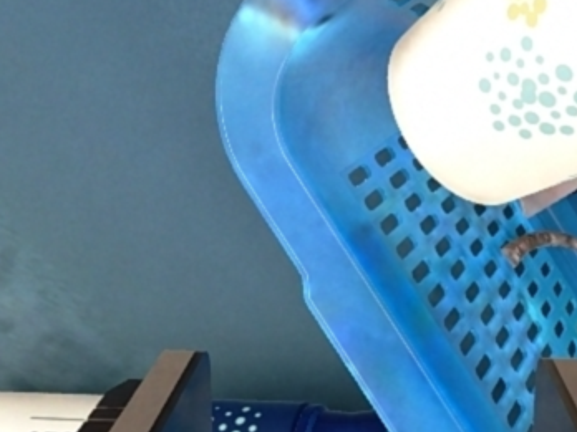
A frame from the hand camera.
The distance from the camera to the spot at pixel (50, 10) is 35.4 centimetres.
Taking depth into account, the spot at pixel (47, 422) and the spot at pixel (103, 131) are 10.9 centimetres apart.
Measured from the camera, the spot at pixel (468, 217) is 27.4 centimetres away.
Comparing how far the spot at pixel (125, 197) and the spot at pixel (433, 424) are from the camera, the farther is the spot at pixel (125, 197).
